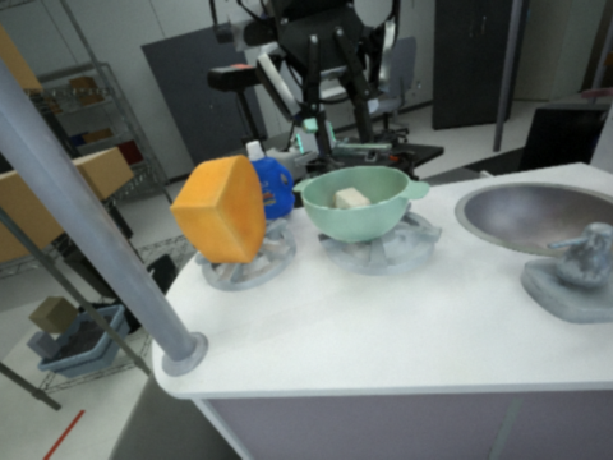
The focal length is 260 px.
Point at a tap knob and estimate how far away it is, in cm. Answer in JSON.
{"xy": [594, 240], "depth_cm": 17.9}
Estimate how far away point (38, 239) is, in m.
0.948
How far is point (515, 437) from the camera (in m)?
0.220
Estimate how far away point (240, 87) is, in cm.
48.5
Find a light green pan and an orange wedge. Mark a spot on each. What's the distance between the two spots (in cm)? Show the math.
Light green pan: pixel (381, 211), depth ≈ 24.4 cm
Orange wedge: pixel (230, 231), depth ≈ 26.6 cm
Difference across the image ≈ 14.9 cm
Depth difference = 26.6 - 24.4 = 2.2 cm
Total distance = sqrt(difference across the image^2 + depth difference^2) = sqrt(14.9^2 + 2.2^2) = 15.1 cm
